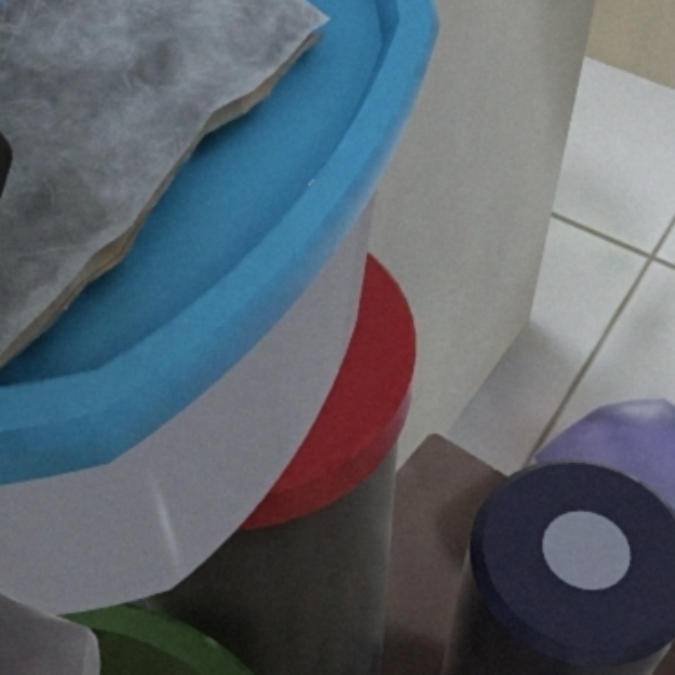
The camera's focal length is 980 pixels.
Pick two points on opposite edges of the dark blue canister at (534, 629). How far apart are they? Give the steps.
Real span ≈ 7.4 cm
Edge pixels: (454, 613), (662, 657)
Apparent span = √((662 − 454)² + (657 − 613)²) = 213 px
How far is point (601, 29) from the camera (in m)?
1.087
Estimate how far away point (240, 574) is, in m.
0.261
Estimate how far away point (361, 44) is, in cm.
18.8
